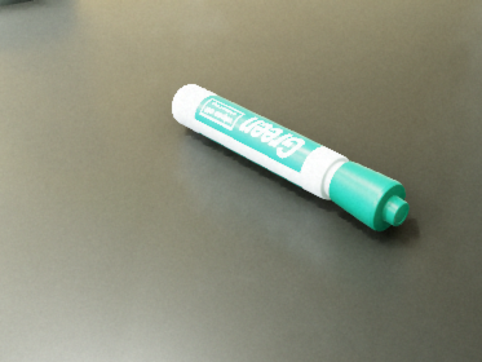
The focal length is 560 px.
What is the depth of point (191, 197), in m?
0.214
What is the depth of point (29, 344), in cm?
15.9
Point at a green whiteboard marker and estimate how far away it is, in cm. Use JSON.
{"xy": [208, 122], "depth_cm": 23.2}
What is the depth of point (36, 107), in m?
0.273
